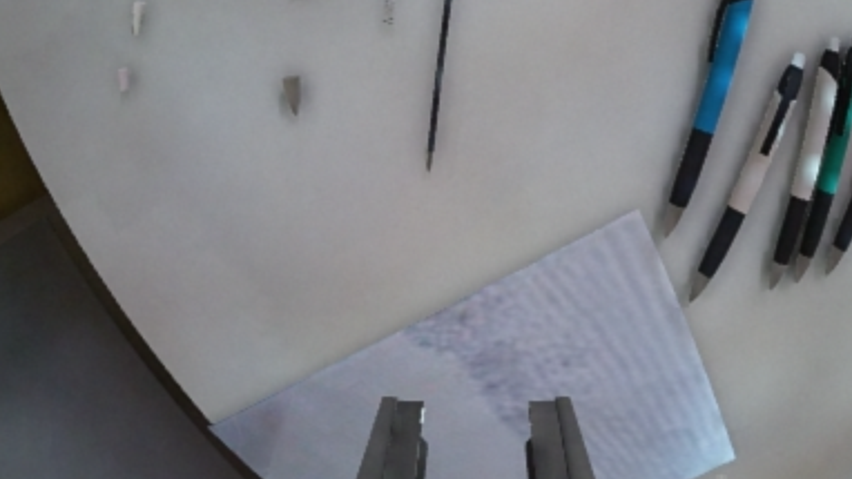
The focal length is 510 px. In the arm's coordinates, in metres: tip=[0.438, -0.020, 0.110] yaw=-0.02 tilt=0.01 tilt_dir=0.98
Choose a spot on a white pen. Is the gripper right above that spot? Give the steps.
White pen: pixel (717, 252)
Going straight down, the gripper lands at: (476, 259)
Error right in the image ≈ 0.119 m
Error up in the image ≈ 0.009 m
Image right, in the arm's axes = (cos(yaw), sin(yaw)) = (cos(-0.02), sin(-0.02)) = (1.000, -0.020)
Image up, in the arm's axes = (-sin(yaw), cos(yaw)) = (0.020, 1.000)
Move = error right × image right + error up × image up = 0.119 × (1.000, -0.020) + 0.009 × (0.020, 1.000) = (0.119, 0.007) m
Goal = tip + move = (0.438, -0.020) + (0.119, 0.007) = (0.557, -0.013) m
Length of the move = √(0.119² + 0.007²) = 0.119 m
Lined up (within 0.02 m)? 0.119 ≥ 0.02, so no
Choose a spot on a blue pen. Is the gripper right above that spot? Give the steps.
Blue pen: pixel (725, 47)
Going straight down, the gripper lands at: (476, 259)
Error right in the image ≈ 0.109 m
Error up in the image ≈ 0.107 m
Image right, in the arm's axes = (cos(yaw), sin(yaw)) = (cos(-0.02), sin(-0.02)) = (1.000, -0.020)
Image up, in the arm's axes = (-sin(yaw), cos(yaw)) = (0.020, 1.000)
Move = error right × image right + error up × image up = 0.109 × (1.000, -0.020) + 0.107 × (0.020, 1.000) = (0.111, 0.105) m
Goal = tip + move = (0.438, -0.020) + (0.111, 0.105) = (0.549, 0.085) m
Length of the move = √(0.111² + 0.105²) = 0.153 m
Lined up (within 0.02 m)? 0.153 ≥ 0.02, so no
